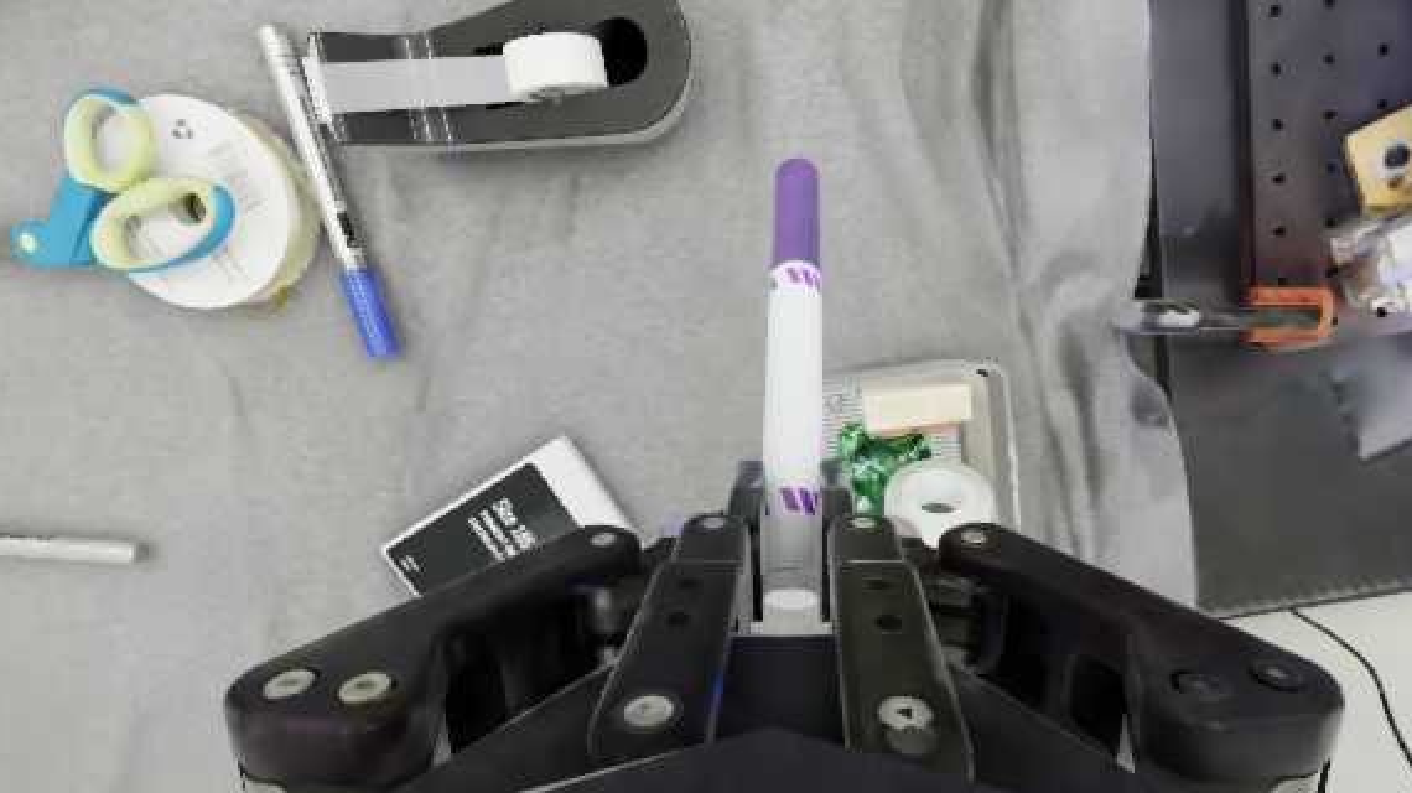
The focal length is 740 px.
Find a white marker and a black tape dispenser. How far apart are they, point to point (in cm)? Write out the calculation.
White marker: pixel (791, 385), depth ≈ 17.7 cm
Black tape dispenser: pixel (395, 75), depth ≈ 31.5 cm
Offset across the image ≈ 21.8 cm
Depth offset = 31.5 − 17.7 = 13.8 cm
Straight-line distance = √(offset across the image² + depth offset²) = √(21.8² + 13.8²) = 25.8 cm
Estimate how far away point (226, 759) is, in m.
0.462
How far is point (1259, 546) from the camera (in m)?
0.431
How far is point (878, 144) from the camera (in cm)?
37.8
